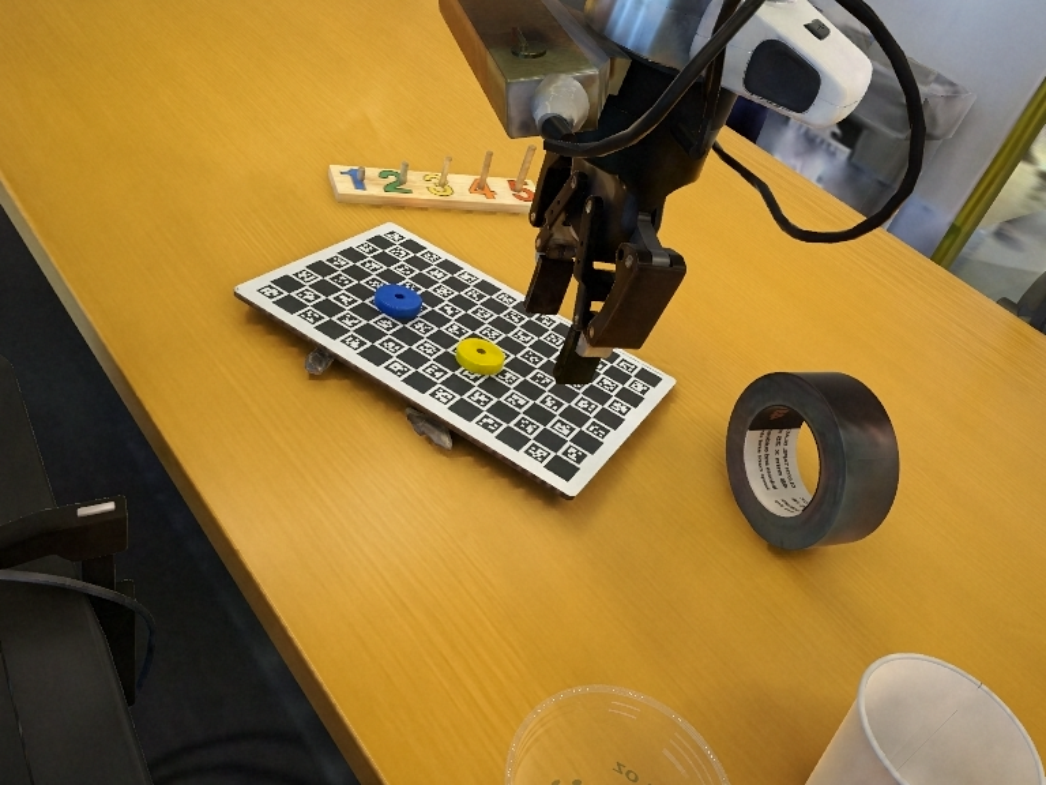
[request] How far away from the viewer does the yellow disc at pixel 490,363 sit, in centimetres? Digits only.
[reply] 68.0
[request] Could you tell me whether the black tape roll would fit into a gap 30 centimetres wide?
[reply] Yes.
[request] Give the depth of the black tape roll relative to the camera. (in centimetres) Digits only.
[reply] 57.5
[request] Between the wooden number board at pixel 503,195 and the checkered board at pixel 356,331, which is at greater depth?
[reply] wooden number board
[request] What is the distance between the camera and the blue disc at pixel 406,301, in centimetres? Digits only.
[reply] 71.4
